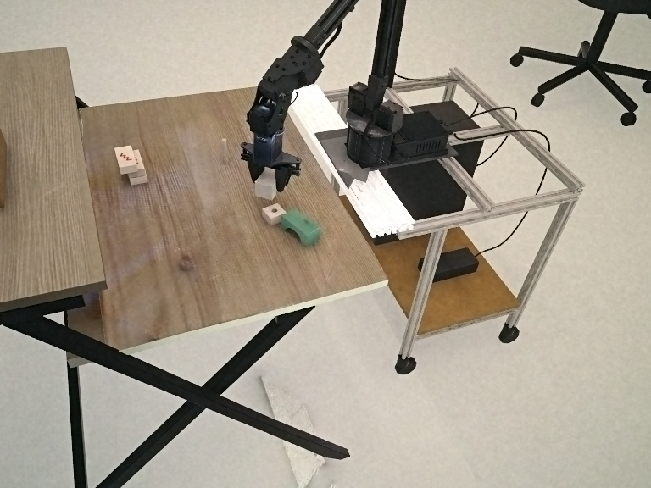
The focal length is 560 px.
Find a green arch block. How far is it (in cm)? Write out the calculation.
Position in the image: (290, 219)
Opposite edges: (283, 214), (317, 240)
Size in pixels = √((317 - 283)² + (240 - 214)²) = 43 px
Actual size ≈ 6.9 cm
Depth = focal length × actual size / size in pixels = 560 × 6.9 / 43 = 89.9 cm
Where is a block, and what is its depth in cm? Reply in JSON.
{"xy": [125, 165], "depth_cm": 94.7}
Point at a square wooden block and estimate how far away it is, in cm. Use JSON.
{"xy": [272, 216], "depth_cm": 92.2}
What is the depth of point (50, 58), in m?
1.02
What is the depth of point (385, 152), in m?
1.07
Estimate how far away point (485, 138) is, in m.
1.26
